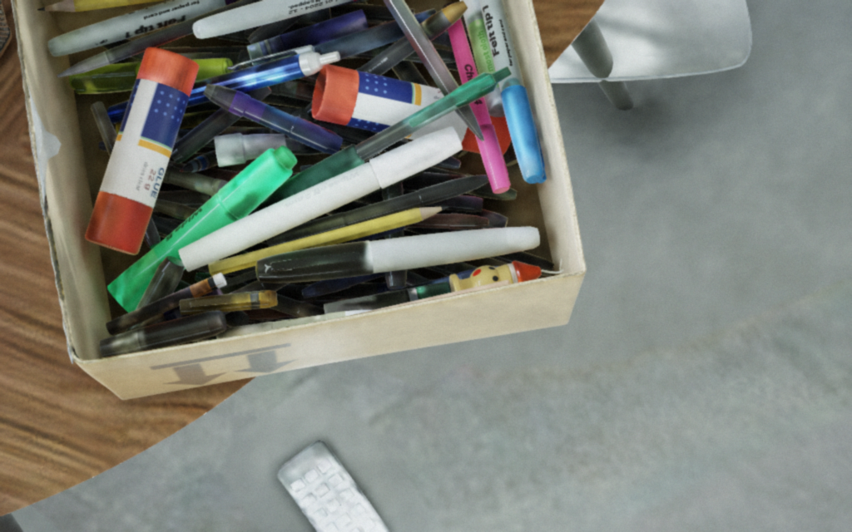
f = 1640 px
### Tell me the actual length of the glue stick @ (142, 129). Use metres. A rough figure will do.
0.07

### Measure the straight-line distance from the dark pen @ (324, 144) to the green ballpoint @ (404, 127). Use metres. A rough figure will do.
0.04

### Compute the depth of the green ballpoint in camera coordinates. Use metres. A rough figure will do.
0.77

